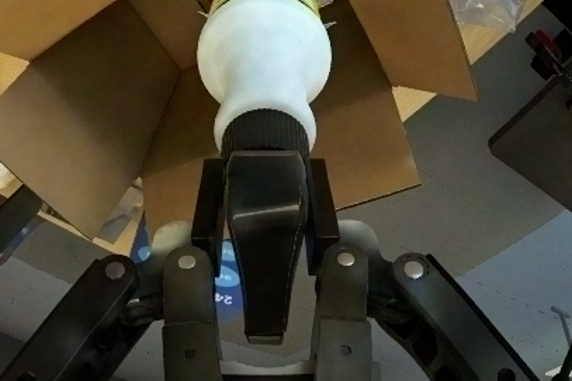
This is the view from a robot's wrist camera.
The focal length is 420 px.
Is the robot's tool lined up with the white spray bottle at <283, 68>, allowing 5 cm of error? Answer yes or no.
yes
By how much should the gripper move forward to bring its tips level with the white spray bottle at <283, 68>? Tell me briefly.
4.2 cm more.
